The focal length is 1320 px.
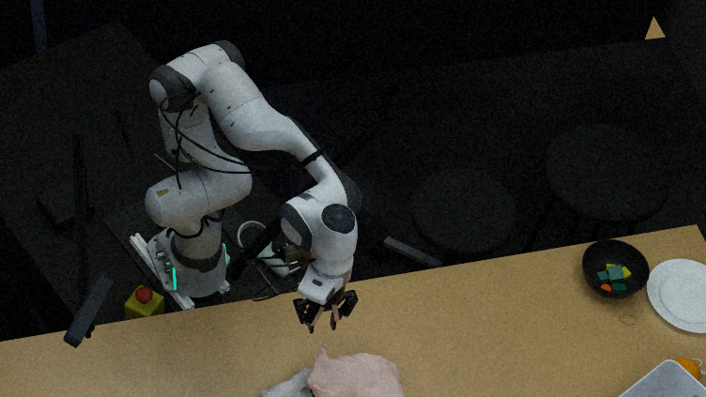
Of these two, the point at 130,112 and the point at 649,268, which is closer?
the point at 649,268

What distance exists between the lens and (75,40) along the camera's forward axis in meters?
3.798

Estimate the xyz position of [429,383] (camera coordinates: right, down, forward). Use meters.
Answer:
(0.181, 0.436, 3.120)

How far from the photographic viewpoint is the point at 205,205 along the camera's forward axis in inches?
118.10

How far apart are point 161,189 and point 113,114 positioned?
0.742 meters

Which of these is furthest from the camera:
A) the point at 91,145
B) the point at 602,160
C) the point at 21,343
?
the point at 602,160

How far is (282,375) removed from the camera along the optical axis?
121.81 inches

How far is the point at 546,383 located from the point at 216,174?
932 millimetres

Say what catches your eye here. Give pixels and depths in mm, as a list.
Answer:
- black bowl (617, 249): 3379 mm
- stool (477, 214): 4153 mm

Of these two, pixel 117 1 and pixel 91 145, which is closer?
pixel 91 145

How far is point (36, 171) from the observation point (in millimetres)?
3499

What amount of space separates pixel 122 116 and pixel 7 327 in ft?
3.166

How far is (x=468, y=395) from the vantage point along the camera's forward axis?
3110mm

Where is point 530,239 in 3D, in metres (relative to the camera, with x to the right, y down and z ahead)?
(0.597, 0.139, 4.436)

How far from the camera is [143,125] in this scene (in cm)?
363.4

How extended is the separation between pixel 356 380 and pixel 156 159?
95.5 cm

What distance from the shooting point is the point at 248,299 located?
3219 mm

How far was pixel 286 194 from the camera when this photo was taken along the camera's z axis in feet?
15.418
